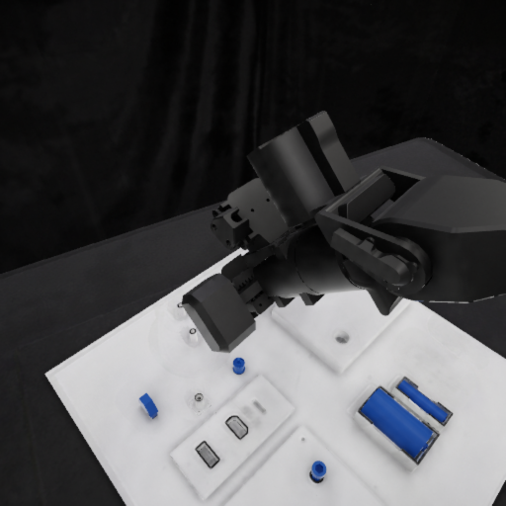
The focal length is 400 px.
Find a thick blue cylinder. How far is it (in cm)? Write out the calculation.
Location: (412, 437)
Edges: (386, 436), (407, 411)
Size in the image = √((407 − 386)² + (436 − 411)²) = 33 px
Real size ≈ 3.1 cm
Distance = focal length × real size ÷ size in the image = 400 × 3.1 ÷ 33 = 37.6 cm
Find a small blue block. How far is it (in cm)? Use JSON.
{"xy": [151, 410], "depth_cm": 38.1}
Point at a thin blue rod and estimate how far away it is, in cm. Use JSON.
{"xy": [428, 407], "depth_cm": 39.1}
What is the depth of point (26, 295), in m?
0.51
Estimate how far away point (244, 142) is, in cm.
159.7
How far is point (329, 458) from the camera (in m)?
0.36
